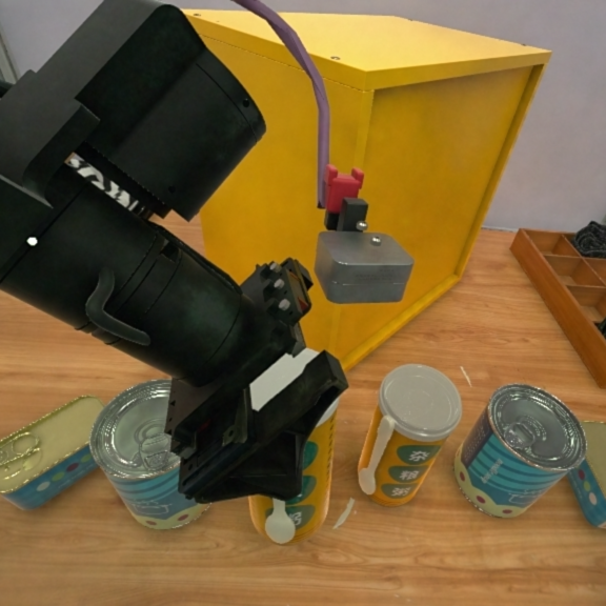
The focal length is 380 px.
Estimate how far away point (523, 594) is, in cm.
34.1
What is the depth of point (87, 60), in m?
0.133
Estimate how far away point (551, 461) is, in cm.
32.3
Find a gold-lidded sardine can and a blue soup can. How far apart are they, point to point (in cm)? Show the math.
Gold-lidded sardine can: at (58, 448), depth ≈ 34.2 cm
Blue soup can: at (510, 469), depth ≈ 33.3 cm
Offset across the image ≈ 40.0 cm
Depth offset = 34.2 − 33.3 = 0.9 cm
Straight-line distance = √(offset across the image² + depth offset²) = √(40.0² + 0.9²) = 40.0 cm
